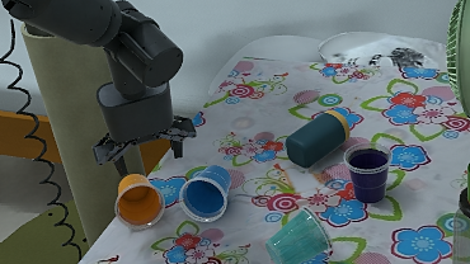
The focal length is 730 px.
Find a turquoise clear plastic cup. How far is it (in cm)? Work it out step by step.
Location: (288, 246)
Edges: (285, 223), (309, 258)
Size in the image = sqrt((309 - 285)^2 + (258 - 223)^2) = 42 px
Real size: about 6.1 cm
Depth = focal length * real size / size in the image = 730 * 6.1 / 42 = 106.0 cm
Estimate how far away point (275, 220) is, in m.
1.163
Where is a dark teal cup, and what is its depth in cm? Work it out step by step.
Location: (332, 127)
Edges: (289, 158), (345, 119)
Size in the image = sqrt((345 - 289)^2 + (158 - 119)^2) = 68 px
Real size: about 12.2 cm
Depth = focal length * real size / size in the image = 730 * 12.2 / 68 = 131.0 cm
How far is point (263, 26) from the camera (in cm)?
229.3
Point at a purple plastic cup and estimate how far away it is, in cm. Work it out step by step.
Location: (370, 180)
Edges: (368, 142), (368, 204)
Size in the image = 204 - 142 = 62 px
Real size: about 10.1 cm
Depth = focal length * real size / size in the image = 730 * 10.1 / 62 = 118.9 cm
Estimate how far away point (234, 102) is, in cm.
149.7
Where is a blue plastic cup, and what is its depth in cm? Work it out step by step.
Location: (196, 197)
Edges: (188, 215), (229, 173)
Size in the image = sqrt((229 - 188)^2 + (215 - 173)^2) = 59 px
Real size: about 9.6 cm
Depth = focal length * real size / size in the image = 730 * 9.6 / 59 = 118.8 cm
